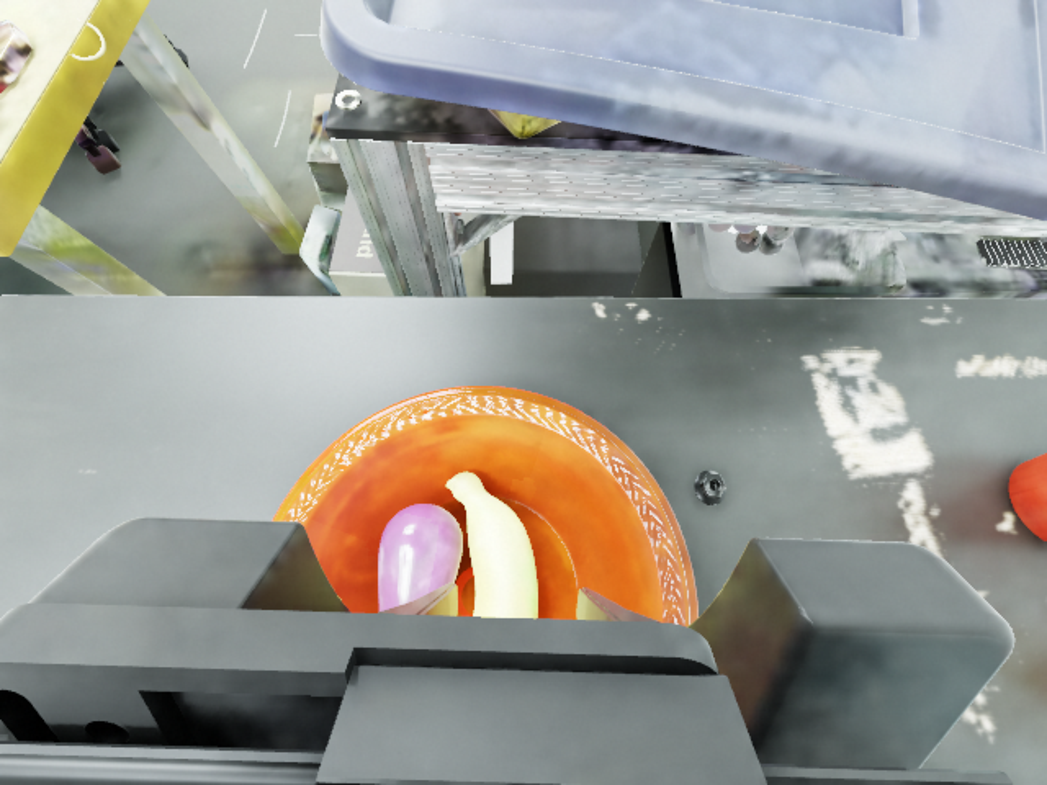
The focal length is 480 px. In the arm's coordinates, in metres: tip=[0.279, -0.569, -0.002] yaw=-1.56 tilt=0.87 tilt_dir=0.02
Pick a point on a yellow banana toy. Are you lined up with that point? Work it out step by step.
Yellow banana toy: at (499, 586)
Spot straight below the gripper: (517, 593)
Error right in the image ≈ -0.008 m
Error up in the image ≈ 0.002 m
Image right, in the arm's axes = (cos(yaw), sin(yaw)) = (cos(-1.56), sin(-1.56)) = (0.011, -1.000)
Image up, in the arm's axes = (-sin(yaw), cos(yaw)) = (1.000, 0.011)
Move = error right × image right + error up × image up = -0.008 × (0.011, -1.000) + 0.002 × (1.000, 0.011) = (0.002, 0.008) m
Target = tip + move = (0.279, -0.569) + (0.002, 0.008) = (0.281, -0.561) m
Distance to move = √(0.002² + 0.008²) = 0.008 m
Lined up (within 0.02 m)? 0.008 < 0.02, so yes
